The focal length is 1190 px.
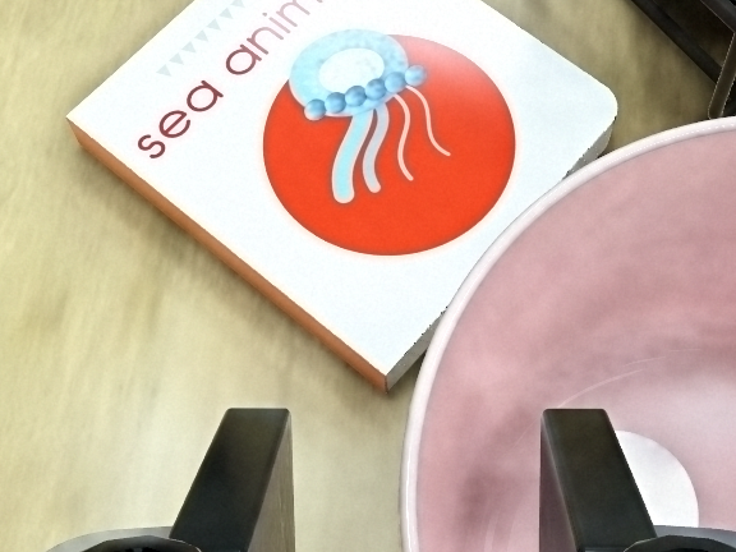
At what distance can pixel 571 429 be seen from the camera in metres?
0.12

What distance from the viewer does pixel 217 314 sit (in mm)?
276

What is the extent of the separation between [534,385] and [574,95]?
74mm

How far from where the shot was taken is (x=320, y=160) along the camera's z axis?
276 mm

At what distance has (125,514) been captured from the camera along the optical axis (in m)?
0.26

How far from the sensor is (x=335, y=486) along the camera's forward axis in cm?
25.9

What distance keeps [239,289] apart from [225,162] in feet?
0.10

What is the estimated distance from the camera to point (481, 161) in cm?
27.5

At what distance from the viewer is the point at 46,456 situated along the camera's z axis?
0.27 m

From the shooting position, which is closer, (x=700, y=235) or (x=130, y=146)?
(x=700, y=235)

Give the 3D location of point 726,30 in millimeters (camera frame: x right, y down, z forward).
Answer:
(92, -63, 302)

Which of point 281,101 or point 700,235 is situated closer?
point 700,235

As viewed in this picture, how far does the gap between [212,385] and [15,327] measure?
1.90 inches

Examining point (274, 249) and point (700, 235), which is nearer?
point (700, 235)

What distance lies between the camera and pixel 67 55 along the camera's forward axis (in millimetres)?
306

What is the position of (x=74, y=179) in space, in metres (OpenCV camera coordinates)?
(-0.071, -0.023, 0.292)

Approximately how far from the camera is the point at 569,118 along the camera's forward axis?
0.913ft

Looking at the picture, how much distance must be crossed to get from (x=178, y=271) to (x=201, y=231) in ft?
0.04

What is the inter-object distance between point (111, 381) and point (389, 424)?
6.4 centimetres

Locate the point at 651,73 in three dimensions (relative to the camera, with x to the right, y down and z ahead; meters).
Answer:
(0.072, -0.051, 0.298)

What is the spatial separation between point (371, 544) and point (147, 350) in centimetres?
6.8
